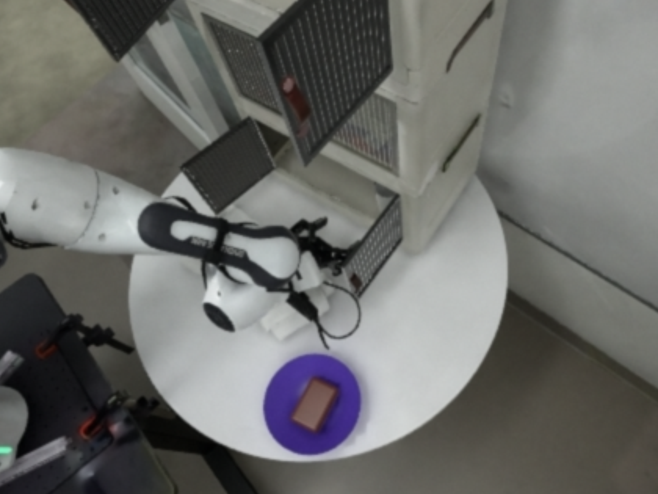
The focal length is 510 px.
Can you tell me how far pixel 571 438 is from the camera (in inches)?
64.01

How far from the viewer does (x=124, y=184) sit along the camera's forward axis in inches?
27.37

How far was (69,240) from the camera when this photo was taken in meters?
0.66

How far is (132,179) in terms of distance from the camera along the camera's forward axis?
2362 millimetres

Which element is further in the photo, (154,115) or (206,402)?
(154,115)

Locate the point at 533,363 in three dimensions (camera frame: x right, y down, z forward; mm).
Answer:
(734, 415, 1747)

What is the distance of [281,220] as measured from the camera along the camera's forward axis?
1.29 metres

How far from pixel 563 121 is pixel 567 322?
2.982ft

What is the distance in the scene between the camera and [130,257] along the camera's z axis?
2.19 metres

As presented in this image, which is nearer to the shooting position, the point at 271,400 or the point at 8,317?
the point at 271,400

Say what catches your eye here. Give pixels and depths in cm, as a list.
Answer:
- purple round dish (287, 381): 109.1 cm
- white storage cabinet (310, 38): 52.2 cm
- reddish-brown block (318, 406): 104.6 cm

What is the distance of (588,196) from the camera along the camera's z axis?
3.548 ft

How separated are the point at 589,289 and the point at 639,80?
762 millimetres

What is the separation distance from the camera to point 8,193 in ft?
1.96

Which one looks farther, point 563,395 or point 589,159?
point 563,395

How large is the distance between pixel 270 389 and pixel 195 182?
1.562 feet

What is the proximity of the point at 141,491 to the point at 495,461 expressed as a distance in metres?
1.15

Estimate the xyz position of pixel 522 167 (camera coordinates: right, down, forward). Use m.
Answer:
(0.462, -0.190, 1.169)
